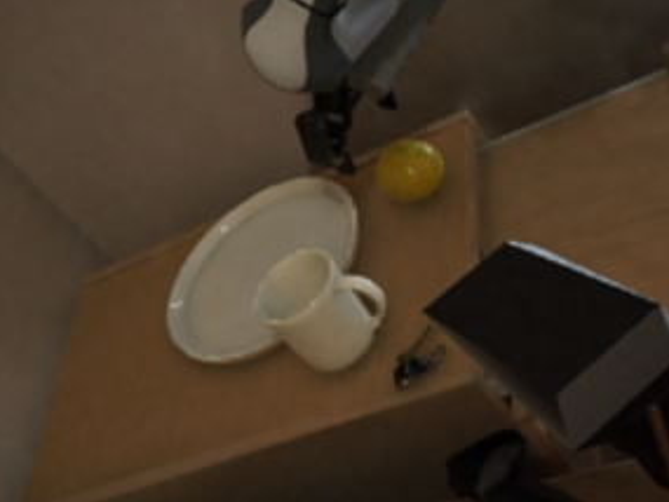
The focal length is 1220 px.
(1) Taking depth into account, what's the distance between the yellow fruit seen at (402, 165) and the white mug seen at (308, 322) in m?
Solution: 0.22 m
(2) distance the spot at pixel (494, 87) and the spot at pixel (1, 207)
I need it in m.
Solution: 0.65 m
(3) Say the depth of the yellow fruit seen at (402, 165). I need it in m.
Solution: 1.28 m
